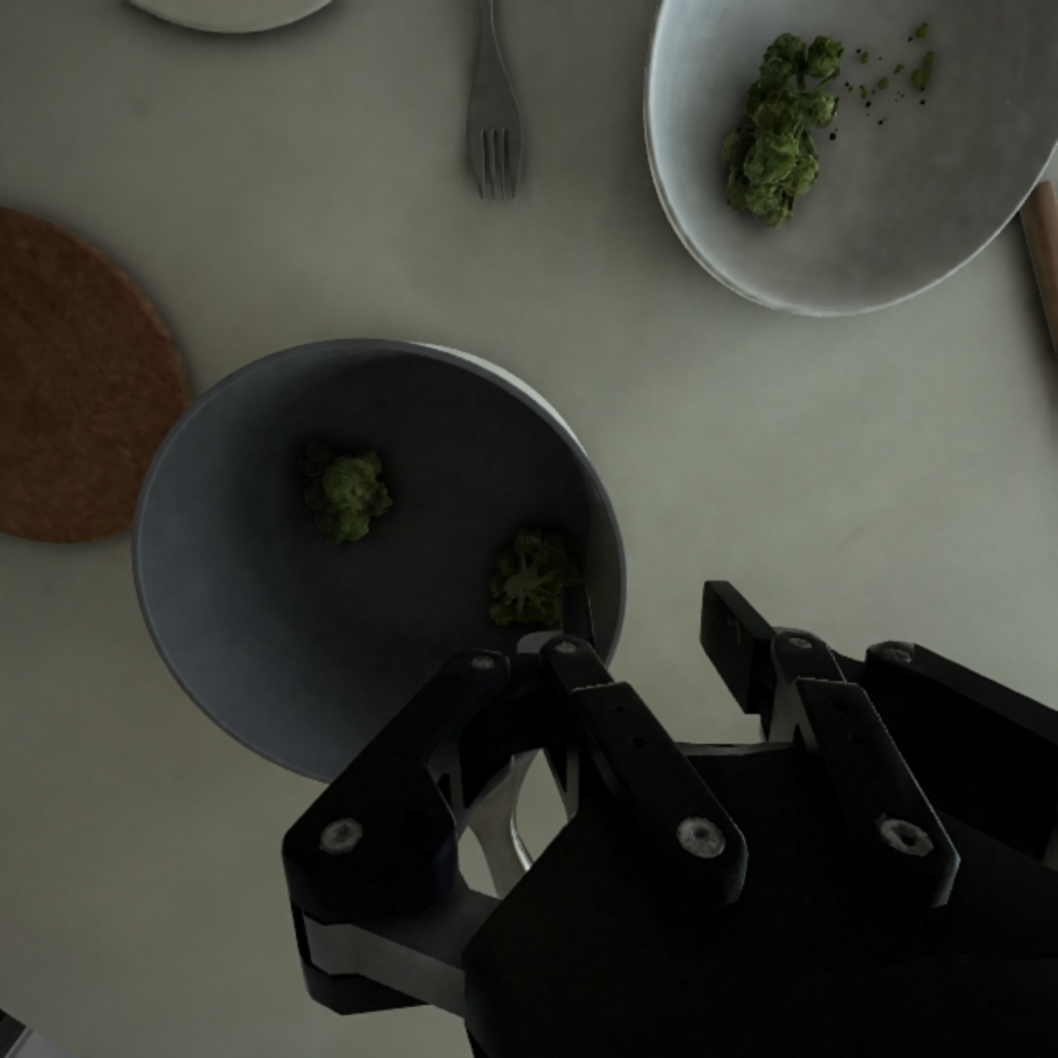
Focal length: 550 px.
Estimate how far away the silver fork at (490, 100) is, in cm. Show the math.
True size ≈ 2.3 cm
Edge pixels: (469, 100), (515, 100)
Size in pixels = 515 - 469 = 46 px
Distance from the camera = focal length × true size / size in pixels = 550 × 2.3 / 46 = 27.5 cm
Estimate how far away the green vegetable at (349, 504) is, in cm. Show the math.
True size ≈ 4.8 cm
Edge pixels: (335, 454), (359, 538)
Size in pixels = √((359 - 335)² + (538 - 454)²) = 87 px
Distance from the camera = focal length × true size / size in pixels = 550 × 4.8 / 87 = 30.3 cm
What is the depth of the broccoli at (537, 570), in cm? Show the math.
True size ≈ 5.6 cm
Edge pixels: (525, 623), (546, 532)
Size in pixels = √((546 - 525)² + (623 - 532)²) = 93 px
Distance from the camera = focal length × true size / size in pixels = 550 × 5.6 / 93 = 33.1 cm
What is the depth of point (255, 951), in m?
0.45
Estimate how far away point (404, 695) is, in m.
0.32
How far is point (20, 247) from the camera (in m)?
0.29
